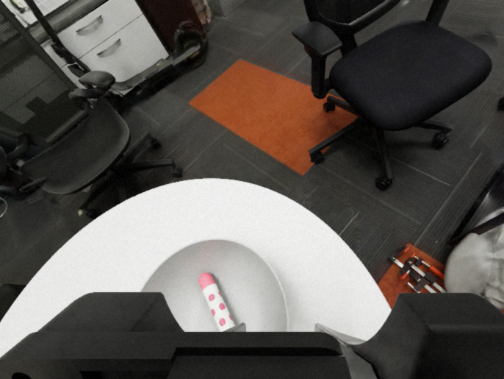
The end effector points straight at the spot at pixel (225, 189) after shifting 0.089m left and 0.037m up.
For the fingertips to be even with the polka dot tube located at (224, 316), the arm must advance 0.073m.
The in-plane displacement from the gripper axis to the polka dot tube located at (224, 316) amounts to 0.063m left and 0.070m down.
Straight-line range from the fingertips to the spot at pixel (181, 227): 0.250m.
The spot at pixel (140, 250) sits 0.289m from the gripper's fingertips.
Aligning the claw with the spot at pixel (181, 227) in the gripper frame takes 0.156m left and 0.017m down.
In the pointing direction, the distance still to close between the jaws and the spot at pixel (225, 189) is 0.229m.
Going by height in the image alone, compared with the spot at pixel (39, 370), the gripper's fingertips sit higher.
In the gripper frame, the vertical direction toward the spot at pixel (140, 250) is down.
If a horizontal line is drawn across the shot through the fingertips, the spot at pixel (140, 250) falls above it.
